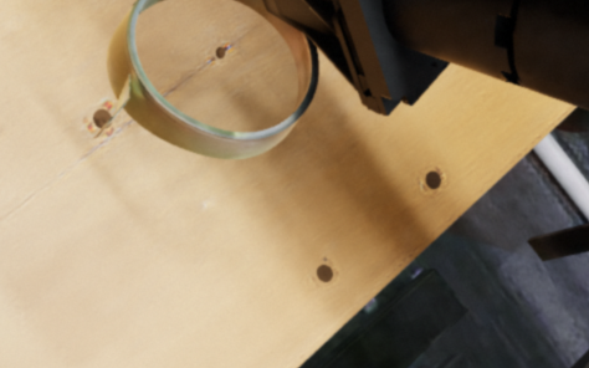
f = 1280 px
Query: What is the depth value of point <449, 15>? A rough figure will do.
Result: 43 centimetres.
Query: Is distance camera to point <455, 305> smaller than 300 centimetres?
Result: Yes
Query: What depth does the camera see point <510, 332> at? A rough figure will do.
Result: Depth: 165 centimetres.
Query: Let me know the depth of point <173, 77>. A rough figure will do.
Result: I'd say 63 centimetres.
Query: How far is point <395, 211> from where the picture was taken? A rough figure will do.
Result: 65 centimetres.
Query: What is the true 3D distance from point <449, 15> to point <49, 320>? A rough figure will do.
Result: roughly 25 centimetres
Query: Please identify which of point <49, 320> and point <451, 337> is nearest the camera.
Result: Pretty sure it's point <49, 320>.
